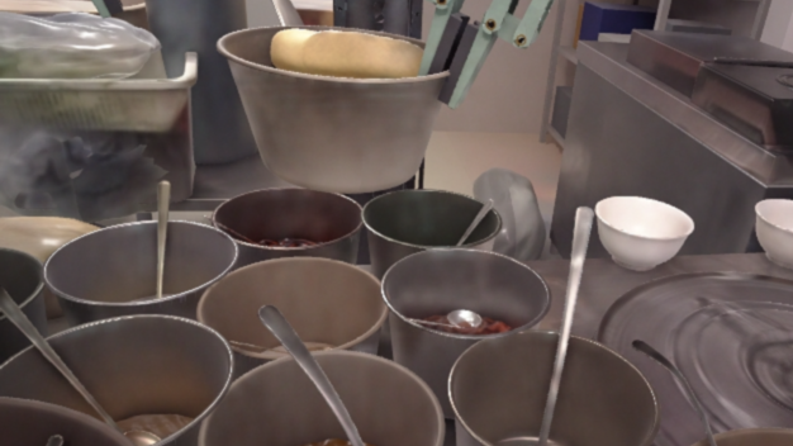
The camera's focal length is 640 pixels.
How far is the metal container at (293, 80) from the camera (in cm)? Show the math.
True size ≈ 13.9 cm
Endpoints: (216, 42), (426, 146)
Apparent size = √((426 − 216)² + (146 − 42)²) = 234 px
Distance = focal length × true size ÷ apparent size = 640 × 13.9 ÷ 234 = 38.0 cm
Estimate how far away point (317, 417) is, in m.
0.438
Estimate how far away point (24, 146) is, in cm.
122.3
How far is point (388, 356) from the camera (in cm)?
57.7
